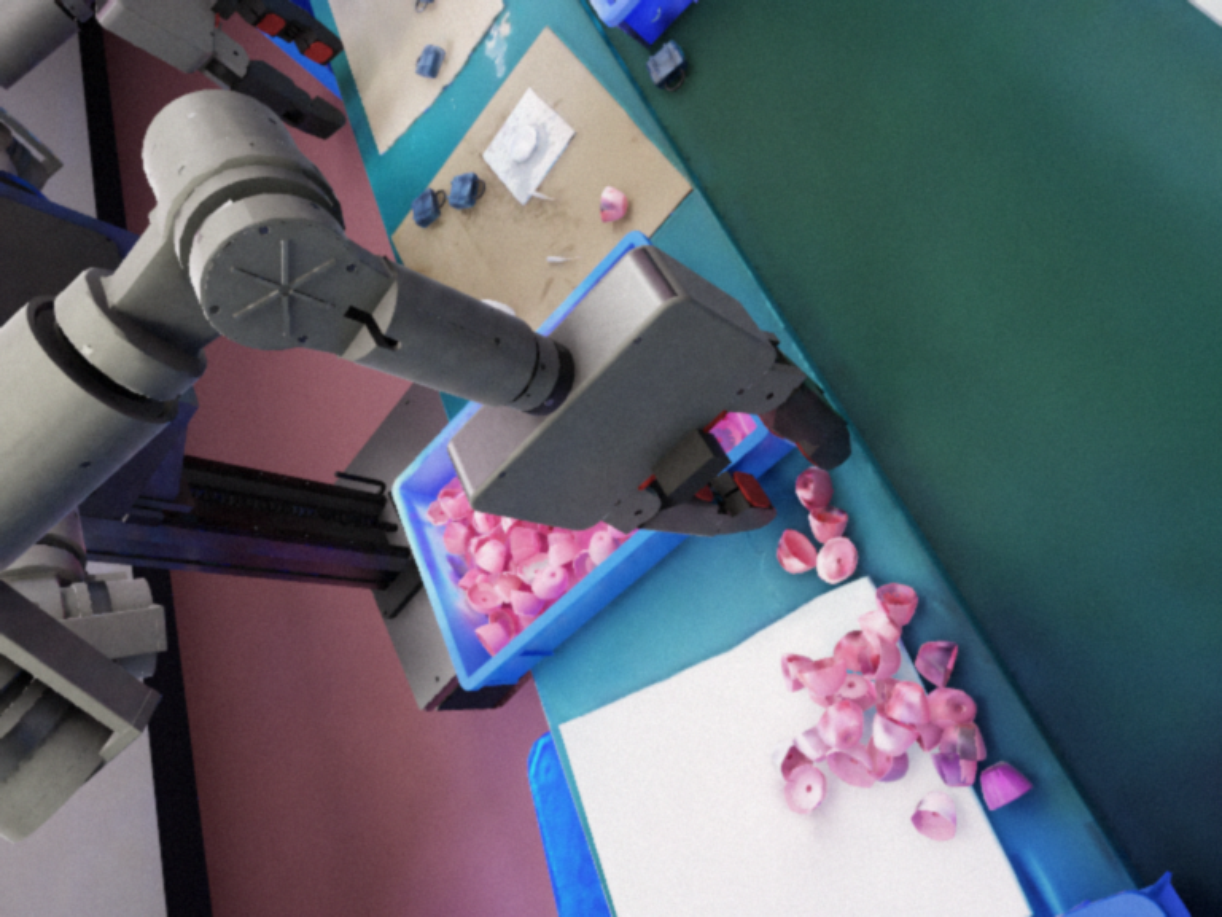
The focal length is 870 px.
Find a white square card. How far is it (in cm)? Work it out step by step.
Location: (552, 132)
Opposite edges: (501, 181), (553, 110)
Size in the image = sqrt((553 - 501)**2 + (181 - 110)**2) = 88 px
Physical size ~ 10.4 cm
Depth = focal length * physical size / size in the image = 870 * 10.4 / 88 = 102.8 cm
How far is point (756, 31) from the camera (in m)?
0.91
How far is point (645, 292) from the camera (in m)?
0.44
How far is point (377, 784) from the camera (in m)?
2.06
